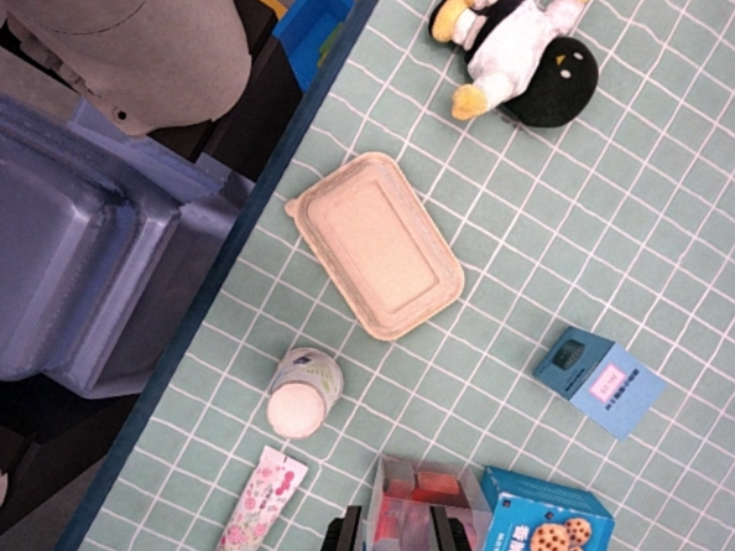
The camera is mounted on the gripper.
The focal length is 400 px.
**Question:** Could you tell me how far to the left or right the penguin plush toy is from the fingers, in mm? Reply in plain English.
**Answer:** My estimate is 114 mm to the right.

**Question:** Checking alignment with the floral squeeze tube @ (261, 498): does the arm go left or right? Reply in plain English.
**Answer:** Easy: left.

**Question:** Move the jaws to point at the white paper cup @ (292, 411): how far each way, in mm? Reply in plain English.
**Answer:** Translate 94 mm to the left and 0 mm up.

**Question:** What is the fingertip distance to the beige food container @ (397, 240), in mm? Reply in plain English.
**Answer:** My estimate: 251 mm.

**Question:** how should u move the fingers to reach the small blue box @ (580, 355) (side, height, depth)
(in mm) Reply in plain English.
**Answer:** That's 185 mm to the right, 44 mm up and 220 mm forward.

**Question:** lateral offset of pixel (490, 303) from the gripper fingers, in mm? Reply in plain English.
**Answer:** Close to 106 mm to the right.

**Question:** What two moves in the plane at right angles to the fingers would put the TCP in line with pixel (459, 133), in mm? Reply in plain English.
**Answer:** Slide 68 mm to the right and 279 mm up.

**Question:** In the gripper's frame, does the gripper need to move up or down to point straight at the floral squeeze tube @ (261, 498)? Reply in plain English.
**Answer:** In the gripper's frame, pointing straight at the floral squeeze tube @ (261, 498) requires the gripper to move down.

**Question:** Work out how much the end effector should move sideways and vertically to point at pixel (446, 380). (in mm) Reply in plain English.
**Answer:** 57 mm to the right and 8 mm up, then it's aligned.

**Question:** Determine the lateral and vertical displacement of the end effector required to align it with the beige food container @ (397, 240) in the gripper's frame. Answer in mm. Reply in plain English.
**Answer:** The sideways and vertical offset from the gripper's axis to the beige food container @ (397, 240) is 2 mm to the right and 157 mm up.

